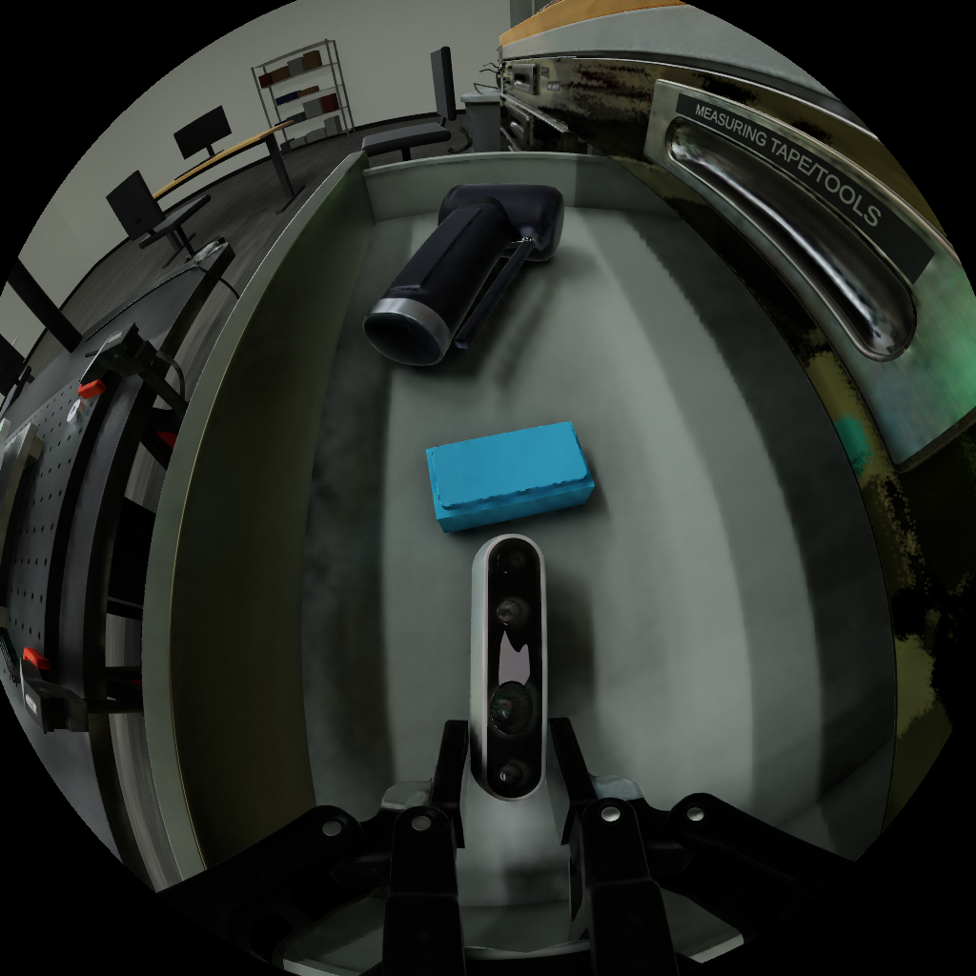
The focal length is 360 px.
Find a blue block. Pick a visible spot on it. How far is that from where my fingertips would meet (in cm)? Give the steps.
Where the fingertips would meet: at (508, 740), depth ≈ 9.6 cm
Blue block: at (556, 466), depth ≈ 13.9 cm
Forward = object depth - fingertip depth = 13.9 - 9.6 = 4.3 cm
Right of the fingertips ≈ 2.0 cm
Down from the fingertips ≈ -8.9 cm
Distance = sqrt(forward^2 + right^2 + down^2) = sqrt(4.3^2 + 2.0^2 + (-8.9)^2) = 10.1 cm
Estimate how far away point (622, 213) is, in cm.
28.0
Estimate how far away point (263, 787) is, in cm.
7.9
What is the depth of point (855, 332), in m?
0.056
